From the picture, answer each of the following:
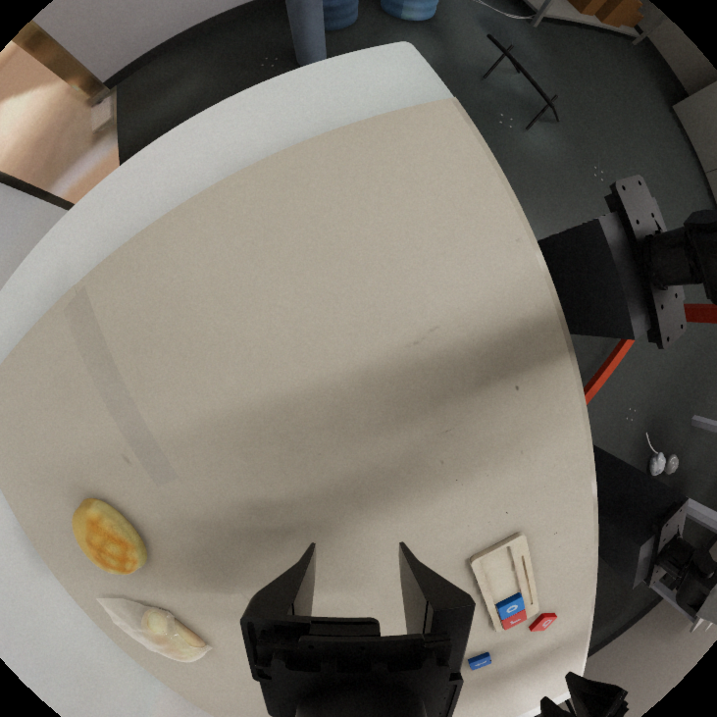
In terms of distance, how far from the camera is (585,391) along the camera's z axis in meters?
0.98

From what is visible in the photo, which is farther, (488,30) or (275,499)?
(488,30)

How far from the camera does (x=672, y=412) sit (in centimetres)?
113.2

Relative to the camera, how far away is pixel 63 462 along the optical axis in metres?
0.24

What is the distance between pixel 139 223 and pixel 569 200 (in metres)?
1.40

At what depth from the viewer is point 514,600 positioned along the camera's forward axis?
26.1 centimetres

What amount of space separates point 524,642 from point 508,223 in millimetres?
550

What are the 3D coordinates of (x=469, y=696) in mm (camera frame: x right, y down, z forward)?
(204, 606, 314)

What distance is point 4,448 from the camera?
23.2cm

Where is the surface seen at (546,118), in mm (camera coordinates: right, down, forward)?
(828, -1038, 939)

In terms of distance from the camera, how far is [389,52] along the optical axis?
20.3cm

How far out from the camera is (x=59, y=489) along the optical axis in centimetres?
24.0

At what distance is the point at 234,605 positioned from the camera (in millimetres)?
262

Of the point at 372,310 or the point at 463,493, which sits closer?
the point at 372,310

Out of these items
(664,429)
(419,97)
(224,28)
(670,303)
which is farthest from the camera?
(664,429)

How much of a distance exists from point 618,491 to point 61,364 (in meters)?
0.88

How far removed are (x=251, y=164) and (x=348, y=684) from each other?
1.070 ft
